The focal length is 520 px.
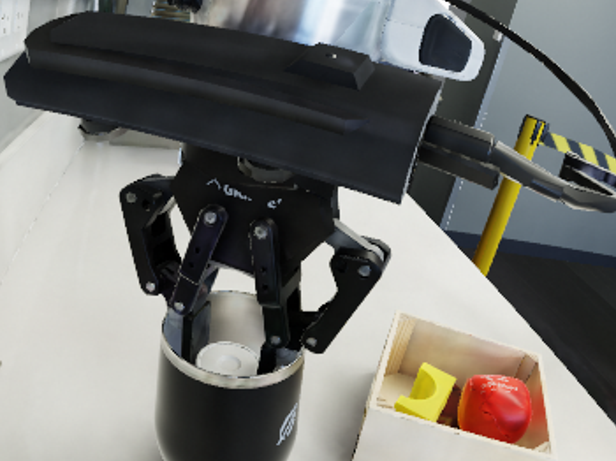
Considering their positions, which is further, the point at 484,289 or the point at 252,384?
the point at 484,289

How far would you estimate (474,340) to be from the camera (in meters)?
0.41

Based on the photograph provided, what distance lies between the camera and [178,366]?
0.24 metres

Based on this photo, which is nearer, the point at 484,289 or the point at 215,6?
the point at 215,6

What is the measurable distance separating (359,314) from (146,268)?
308 mm

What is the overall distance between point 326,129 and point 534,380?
1.138 ft

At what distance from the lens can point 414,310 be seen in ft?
1.83

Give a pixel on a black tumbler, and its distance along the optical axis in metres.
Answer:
(229,416), 0.244 metres

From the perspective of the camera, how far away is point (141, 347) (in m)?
0.42

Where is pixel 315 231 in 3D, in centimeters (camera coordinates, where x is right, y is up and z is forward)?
(0.3, 0.0, 22.9)

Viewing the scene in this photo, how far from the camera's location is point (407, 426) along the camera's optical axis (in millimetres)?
304

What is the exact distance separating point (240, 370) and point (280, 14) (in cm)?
18.4

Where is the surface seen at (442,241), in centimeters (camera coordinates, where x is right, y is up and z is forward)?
(20.2, -1.5, 76.5)

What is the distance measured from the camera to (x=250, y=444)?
0.25 m

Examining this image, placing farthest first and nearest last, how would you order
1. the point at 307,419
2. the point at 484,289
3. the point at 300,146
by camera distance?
the point at 484,289
the point at 307,419
the point at 300,146

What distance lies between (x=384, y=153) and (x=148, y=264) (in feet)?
0.58

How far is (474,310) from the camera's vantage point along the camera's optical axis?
1.918 ft

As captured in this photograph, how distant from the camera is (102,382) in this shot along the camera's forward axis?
0.37 m
